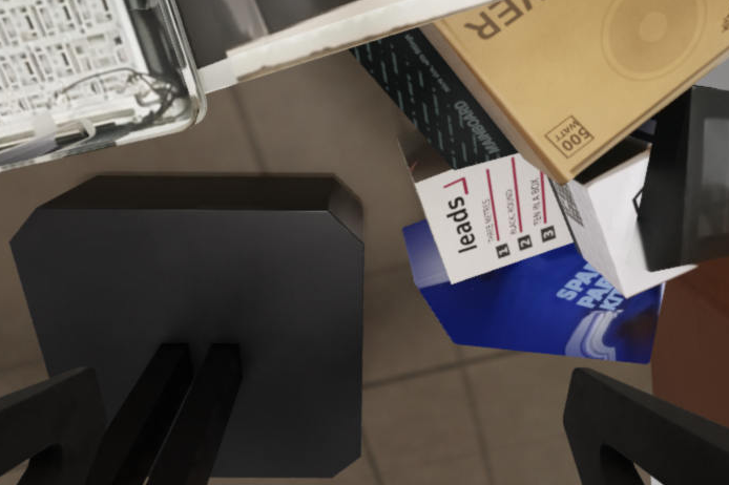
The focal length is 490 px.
The forward distance from the fingertips along the gripper's pointing direction to pixel (485, 92) is 34.6cm.
In the wrist camera image, the vertical offset of pixel (89, 107) from the gripper's pointing line is 3.3cm up.
Measured in the wrist cam image, pixel (485, 92)'s vertical distance from the end effector's aim line is 2.4cm up.
The forward offset of pixel (89, 107) from the gripper's fingertips along the gripper's pointing direction is 18.0cm.
